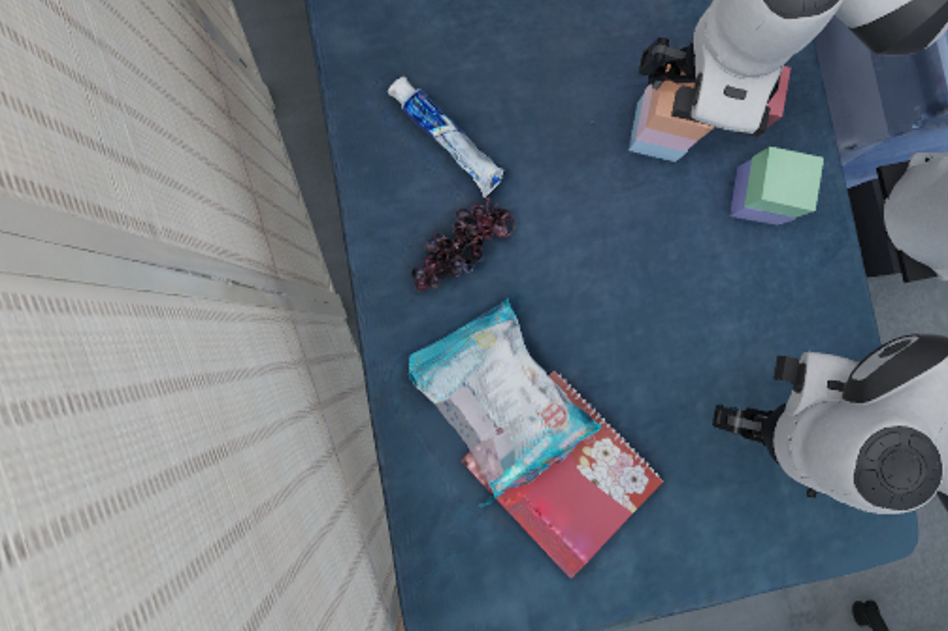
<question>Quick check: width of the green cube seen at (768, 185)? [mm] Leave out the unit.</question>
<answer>88</answer>
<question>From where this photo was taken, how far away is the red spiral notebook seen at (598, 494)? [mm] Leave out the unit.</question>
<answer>1139</answer>
